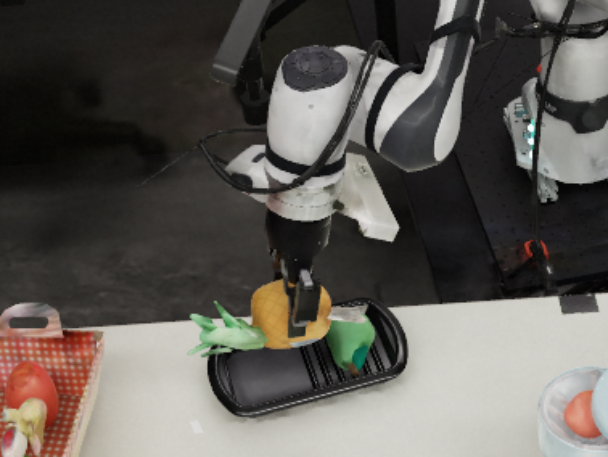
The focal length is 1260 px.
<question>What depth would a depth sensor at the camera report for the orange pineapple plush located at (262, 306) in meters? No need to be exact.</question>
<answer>1.5</answer>
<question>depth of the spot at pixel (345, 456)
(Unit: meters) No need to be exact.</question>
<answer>1.5</answer>
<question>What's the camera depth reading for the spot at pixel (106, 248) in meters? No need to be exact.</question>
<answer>3.0</answer>
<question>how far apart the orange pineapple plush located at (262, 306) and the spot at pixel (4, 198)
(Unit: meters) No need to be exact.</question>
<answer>1.9</answer>
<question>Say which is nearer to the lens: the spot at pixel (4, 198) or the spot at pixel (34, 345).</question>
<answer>spot at pixel (34, 345)</answer>
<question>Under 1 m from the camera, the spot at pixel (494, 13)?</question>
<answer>No.</answer>
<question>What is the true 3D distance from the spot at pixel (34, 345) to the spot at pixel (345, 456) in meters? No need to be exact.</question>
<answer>0.4</answer>
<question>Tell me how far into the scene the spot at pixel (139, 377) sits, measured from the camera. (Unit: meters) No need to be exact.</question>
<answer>1.7</answer>
